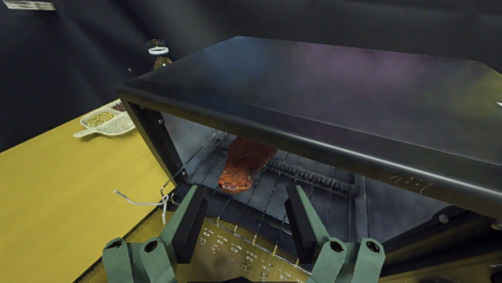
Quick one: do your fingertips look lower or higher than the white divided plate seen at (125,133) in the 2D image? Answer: lower
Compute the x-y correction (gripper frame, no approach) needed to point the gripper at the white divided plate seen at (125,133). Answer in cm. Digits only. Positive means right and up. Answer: [-28.9, -2.7]
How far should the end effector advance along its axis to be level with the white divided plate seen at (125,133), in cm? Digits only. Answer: 22.6
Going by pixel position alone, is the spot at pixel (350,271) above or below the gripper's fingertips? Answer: below
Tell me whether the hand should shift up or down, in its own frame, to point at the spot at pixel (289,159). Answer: down
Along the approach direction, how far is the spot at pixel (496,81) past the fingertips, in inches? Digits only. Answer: 1.5
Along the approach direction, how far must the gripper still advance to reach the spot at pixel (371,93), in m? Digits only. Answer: 0.009
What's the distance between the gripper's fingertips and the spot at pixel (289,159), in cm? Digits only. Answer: 15.7
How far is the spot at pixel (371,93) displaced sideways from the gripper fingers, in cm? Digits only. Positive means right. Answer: 10.0
